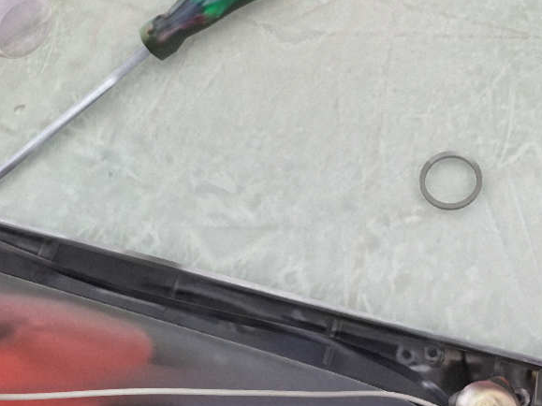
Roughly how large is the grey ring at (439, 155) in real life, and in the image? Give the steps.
Real size ~ 3.0 cm
Opposite edges: (419, 180), (481, 180)
Apparent size = 481 - 419 = 62 px
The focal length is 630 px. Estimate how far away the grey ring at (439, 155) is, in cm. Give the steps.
Distance from the camera = focal length * real size / apparent size = 630 * 3.0 / 62 = 30.5 cm
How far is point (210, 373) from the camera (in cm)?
21.0
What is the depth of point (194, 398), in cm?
19.5
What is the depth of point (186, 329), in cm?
24.1
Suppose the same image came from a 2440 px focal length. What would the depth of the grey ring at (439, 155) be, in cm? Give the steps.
Distance from the camera = focal length * real size / apparent size = 2440 * 3.0 / 62 = 118.1 cm
